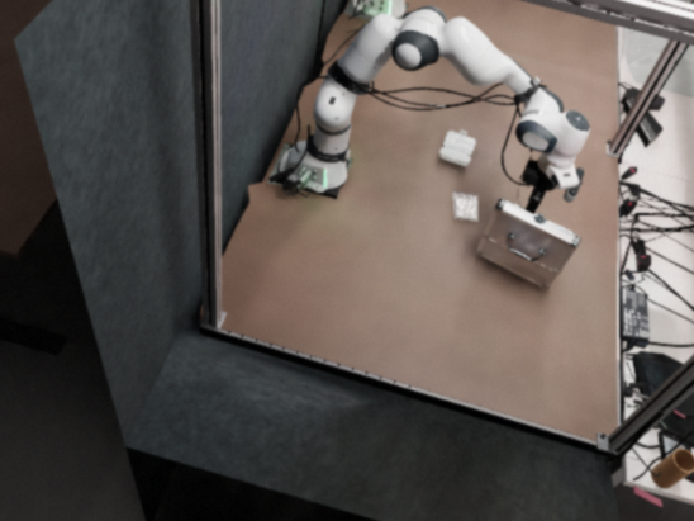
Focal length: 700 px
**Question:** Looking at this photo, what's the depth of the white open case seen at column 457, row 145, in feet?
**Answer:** In camera coordinates, the white open case seen at column 457, row 145 has a depth of 8.1 feet.

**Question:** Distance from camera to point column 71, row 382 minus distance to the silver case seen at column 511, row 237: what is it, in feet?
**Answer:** Compared with the silver case seen at column 511, row 237, point column 71, row 382 is farther from the lens by 1.9 feet.

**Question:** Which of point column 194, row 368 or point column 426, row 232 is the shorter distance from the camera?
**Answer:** Comparing point column 194, row 368 and point column 426, row 232, the smaller distance from the camera belongs to point column 194, row 368.

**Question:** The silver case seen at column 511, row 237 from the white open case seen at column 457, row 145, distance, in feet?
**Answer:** In the real scene, the silver case seen at column 511, row 237 and the white open case seen at column 457, row 145 are separated by 1.9 feet, point to point.

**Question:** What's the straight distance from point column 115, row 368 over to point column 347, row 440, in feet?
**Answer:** The estimated distance from point column 347, row 440 to point column 115, row 368 is 2.1 feet.

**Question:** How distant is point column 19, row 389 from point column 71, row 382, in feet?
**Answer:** Straight-line distance, point column 71, row 382 to point column 19, row 389: 0.6 feet.

